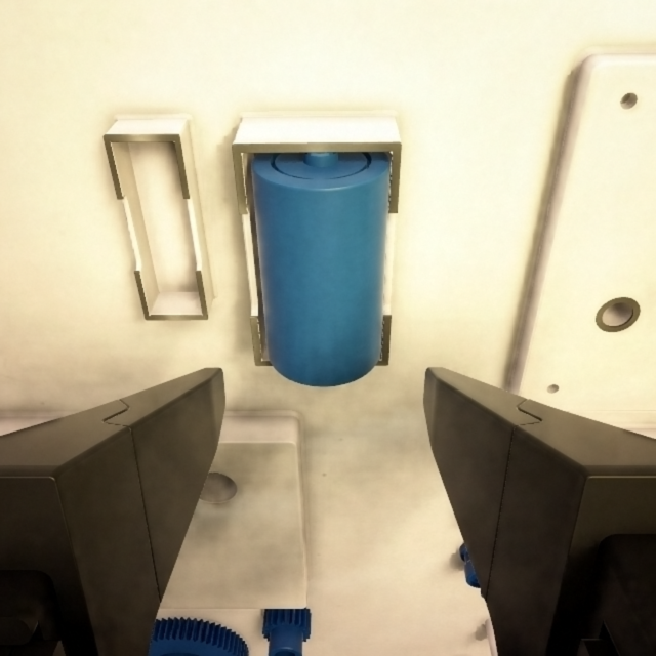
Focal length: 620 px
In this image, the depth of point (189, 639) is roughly 11.6 inches.
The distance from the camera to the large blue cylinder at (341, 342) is 6.3 inches.
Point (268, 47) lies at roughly 5.8 inches from the camera.
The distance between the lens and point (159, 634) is 11.6 inches.
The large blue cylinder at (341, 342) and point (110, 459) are 3.2 inches apart.
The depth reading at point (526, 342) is 7.6 inches.
